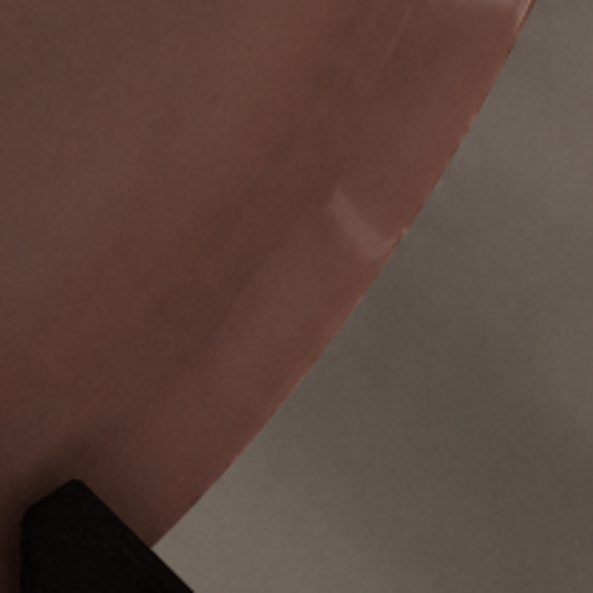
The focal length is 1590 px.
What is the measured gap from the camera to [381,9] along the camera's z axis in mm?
273

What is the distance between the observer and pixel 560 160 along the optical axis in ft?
1.157

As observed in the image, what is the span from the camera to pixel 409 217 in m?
0.282

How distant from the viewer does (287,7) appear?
0.809 feet

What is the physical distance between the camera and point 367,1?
27.0cm

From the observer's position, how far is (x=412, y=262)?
0.387 m

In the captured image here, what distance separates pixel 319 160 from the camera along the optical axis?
0.280 metres

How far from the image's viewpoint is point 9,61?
0.185m

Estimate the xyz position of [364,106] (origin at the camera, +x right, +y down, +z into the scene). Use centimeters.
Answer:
(1.2, -3.4, 28.0)

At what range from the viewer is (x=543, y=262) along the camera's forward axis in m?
0.364

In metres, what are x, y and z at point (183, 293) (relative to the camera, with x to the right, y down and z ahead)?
(-0.019, -0.001, 0.267)

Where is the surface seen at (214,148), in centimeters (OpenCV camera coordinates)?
(-1.3, -2.3, 25.2)
